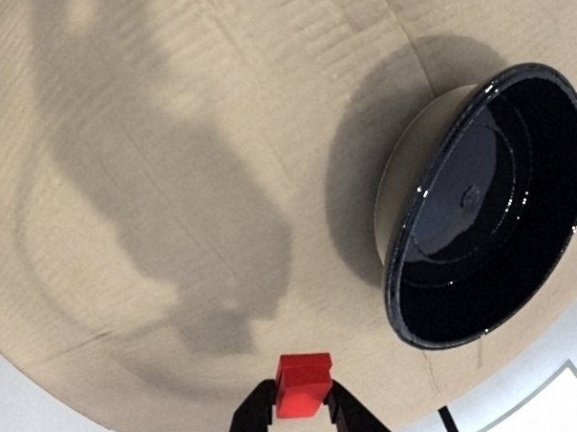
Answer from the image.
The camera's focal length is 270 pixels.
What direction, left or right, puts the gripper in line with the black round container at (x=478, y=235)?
Right
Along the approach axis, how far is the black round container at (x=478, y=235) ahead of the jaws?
40 mm
